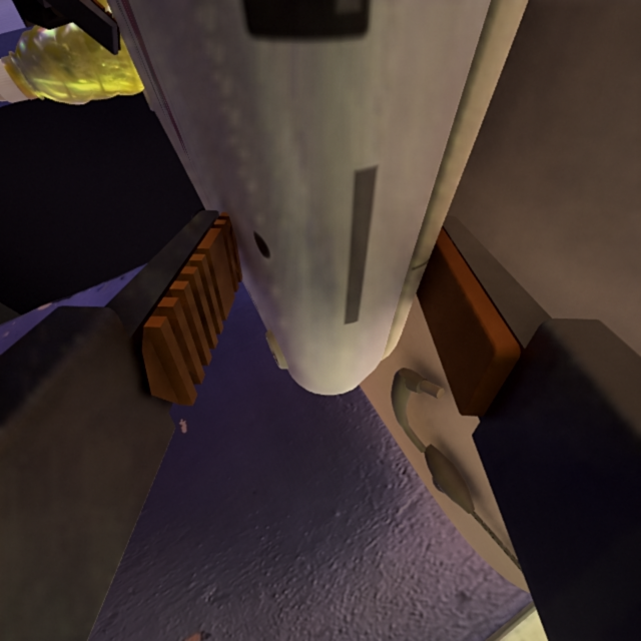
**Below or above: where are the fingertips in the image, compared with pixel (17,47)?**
below

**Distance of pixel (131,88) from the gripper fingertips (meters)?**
0.409 meters

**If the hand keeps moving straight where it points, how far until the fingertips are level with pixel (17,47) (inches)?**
12.7 inches

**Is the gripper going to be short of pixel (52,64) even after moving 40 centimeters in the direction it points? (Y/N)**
N

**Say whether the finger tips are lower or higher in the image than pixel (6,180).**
lower

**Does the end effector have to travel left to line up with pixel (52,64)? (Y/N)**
Y

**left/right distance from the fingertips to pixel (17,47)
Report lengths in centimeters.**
29.5 centimeters left

